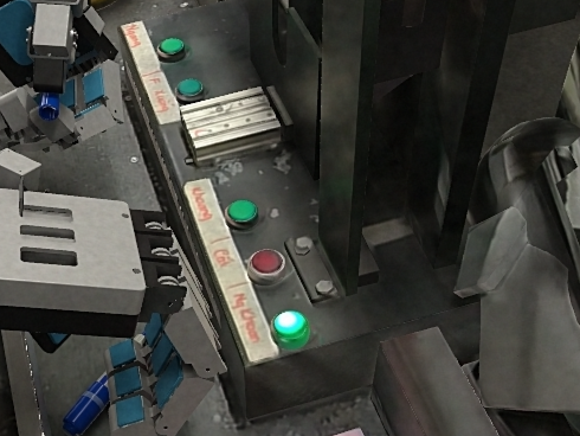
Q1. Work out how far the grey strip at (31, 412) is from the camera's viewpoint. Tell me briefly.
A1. About 65.5 cm.

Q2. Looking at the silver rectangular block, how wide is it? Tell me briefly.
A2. My estimate is 8.1 cm.

